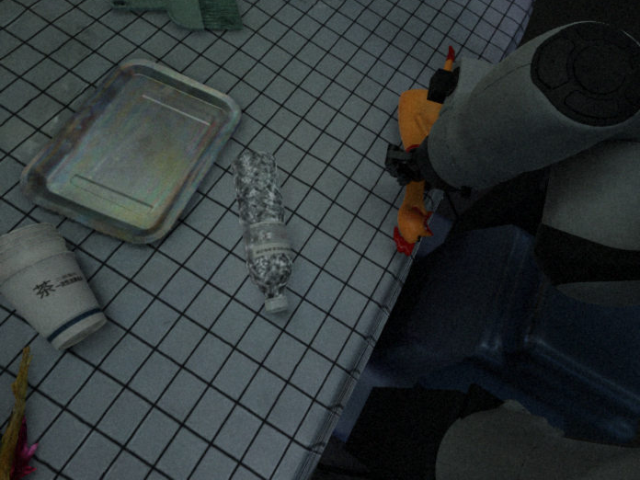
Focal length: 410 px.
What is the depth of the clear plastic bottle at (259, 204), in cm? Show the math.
Real span ~ 18.8 cm
Edge pixels: (251, 151), (275, 296)
Span in pixels = sqrt((275 - 251)**2 + (296 - 151)**2) = 147 px
Distance from the camera = focal length * real span / span in pixels = 410 * 18.8 / 147 = 52.4 cm
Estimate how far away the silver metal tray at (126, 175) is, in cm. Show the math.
Real span ~ 25.3 cm
Edge pixels: (81, 223), (179, 73)
Span in pixels = sqrt((179 - 81)**2 + (223 - 73)**2) = 179 px
Distance from the camera = focal length * real span / span in pixels = 410 * 25.3 / 179 = 57.9 cm
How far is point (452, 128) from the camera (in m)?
0.353
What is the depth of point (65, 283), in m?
0.430
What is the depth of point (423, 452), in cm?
52.6
